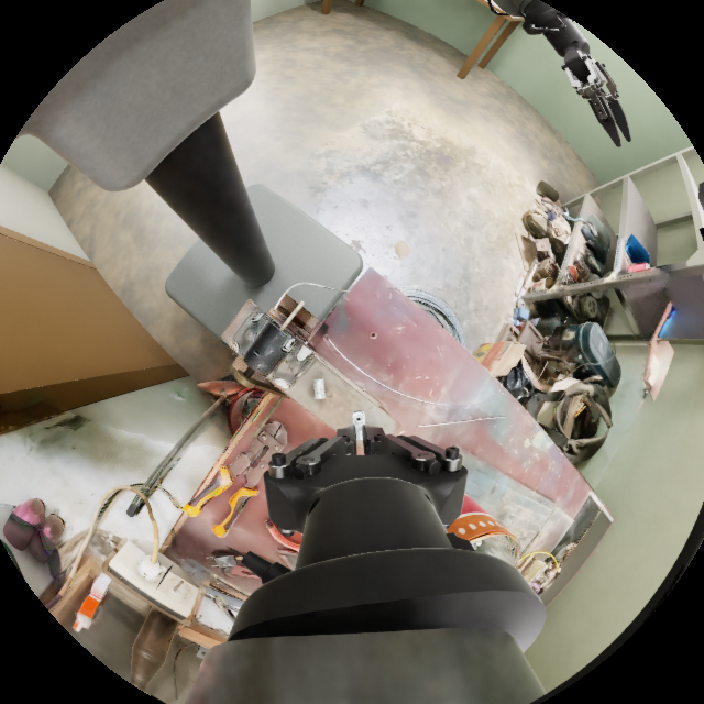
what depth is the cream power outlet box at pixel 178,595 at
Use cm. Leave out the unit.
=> 23.1
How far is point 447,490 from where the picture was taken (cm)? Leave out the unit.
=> 9.8
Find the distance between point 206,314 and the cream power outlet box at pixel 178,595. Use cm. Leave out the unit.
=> 85.8
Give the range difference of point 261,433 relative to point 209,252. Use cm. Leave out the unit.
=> -54.0
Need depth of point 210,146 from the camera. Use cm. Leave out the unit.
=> 23.1
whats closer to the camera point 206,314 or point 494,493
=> point 494,493
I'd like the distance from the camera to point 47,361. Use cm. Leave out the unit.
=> 37.7
